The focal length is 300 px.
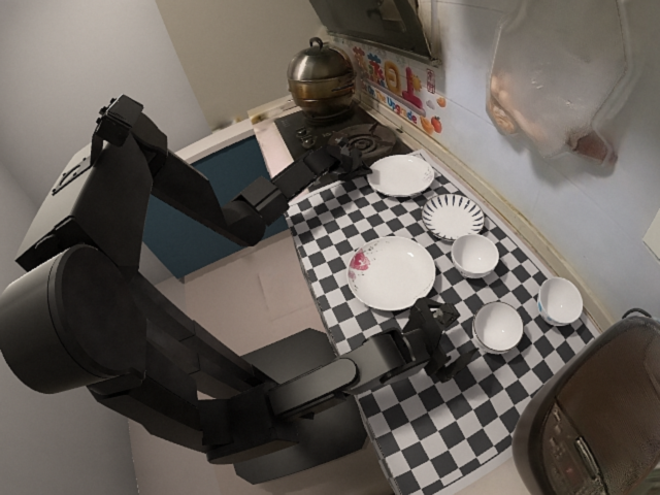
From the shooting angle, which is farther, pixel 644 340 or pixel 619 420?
pixel 644 340

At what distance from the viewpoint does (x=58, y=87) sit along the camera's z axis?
3.008ft

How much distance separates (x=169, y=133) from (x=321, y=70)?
3.046ft

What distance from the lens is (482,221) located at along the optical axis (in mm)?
727

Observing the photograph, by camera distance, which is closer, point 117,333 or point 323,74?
point 117,333

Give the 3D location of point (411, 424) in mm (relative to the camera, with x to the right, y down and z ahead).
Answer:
(156, 337, 482)

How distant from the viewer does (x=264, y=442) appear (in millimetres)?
372

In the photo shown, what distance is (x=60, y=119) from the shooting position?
40.55 inches

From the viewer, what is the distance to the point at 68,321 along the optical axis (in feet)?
0.487

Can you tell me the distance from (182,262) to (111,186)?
1742 millimetres

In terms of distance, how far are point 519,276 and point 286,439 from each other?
623 millimetres

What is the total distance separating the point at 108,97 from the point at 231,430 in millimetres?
1633

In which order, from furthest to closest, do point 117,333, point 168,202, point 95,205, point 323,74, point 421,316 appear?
point 323,74
point 168,202
point 421,316
point 95,205
point 117,333

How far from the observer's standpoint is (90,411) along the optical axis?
1.107 m

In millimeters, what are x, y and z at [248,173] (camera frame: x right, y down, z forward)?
(-469, -422, 1620)

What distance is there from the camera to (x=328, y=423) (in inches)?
41.57

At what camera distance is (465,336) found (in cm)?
57.0
